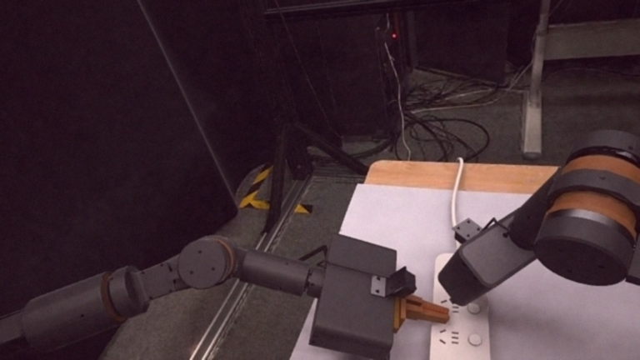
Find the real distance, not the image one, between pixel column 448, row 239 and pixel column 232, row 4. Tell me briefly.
About 1.4 metres apart.
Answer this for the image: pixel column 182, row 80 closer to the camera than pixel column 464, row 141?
yep
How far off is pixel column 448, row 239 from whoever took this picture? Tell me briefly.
Depth: 0.6 metres.
